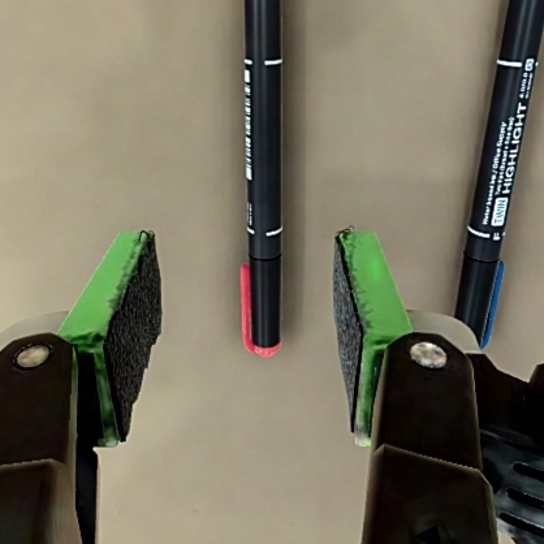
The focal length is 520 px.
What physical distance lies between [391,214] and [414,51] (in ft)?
0.166

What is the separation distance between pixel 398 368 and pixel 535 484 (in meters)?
0.021

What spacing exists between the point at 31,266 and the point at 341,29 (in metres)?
0.126

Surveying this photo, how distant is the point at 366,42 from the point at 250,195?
55mm

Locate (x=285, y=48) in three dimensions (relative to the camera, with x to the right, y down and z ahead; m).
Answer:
(0.004, -0.063, 0.140)

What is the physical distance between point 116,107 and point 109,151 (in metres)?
0.014

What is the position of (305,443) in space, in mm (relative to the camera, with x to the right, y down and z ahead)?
(13, 65, 218)

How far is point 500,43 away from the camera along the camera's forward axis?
0.441 ft

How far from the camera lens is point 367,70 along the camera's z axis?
0.468 feet

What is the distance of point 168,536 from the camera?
0.813ft

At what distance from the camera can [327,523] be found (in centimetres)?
24.2

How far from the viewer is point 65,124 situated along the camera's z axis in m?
0.152

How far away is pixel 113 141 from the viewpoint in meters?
0.154

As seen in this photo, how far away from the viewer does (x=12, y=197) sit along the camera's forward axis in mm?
165

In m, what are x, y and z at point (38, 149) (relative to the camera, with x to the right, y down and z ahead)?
(-0.071, -0.038, 0.156)

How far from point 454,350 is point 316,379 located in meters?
0.128

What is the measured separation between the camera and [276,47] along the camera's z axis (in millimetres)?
131

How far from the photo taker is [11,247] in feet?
0.571
